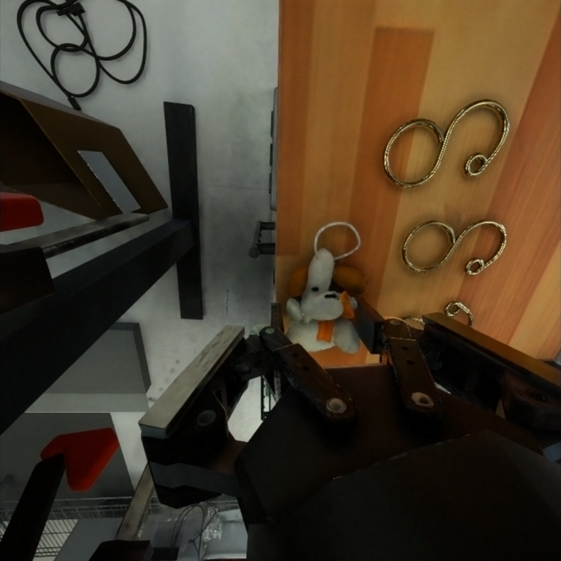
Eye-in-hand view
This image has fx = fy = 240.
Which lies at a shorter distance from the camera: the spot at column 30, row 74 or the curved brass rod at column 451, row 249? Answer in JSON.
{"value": "curved brass rod at column 451, row 249"}
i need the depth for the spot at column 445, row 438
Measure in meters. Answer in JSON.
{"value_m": 0.066}
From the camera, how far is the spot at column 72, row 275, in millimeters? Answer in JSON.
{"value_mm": 306}
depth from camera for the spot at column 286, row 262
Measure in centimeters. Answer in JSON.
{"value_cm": 16.5}
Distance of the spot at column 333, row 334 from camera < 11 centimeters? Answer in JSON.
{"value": false}
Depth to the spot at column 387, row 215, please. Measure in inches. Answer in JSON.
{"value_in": 6.1}
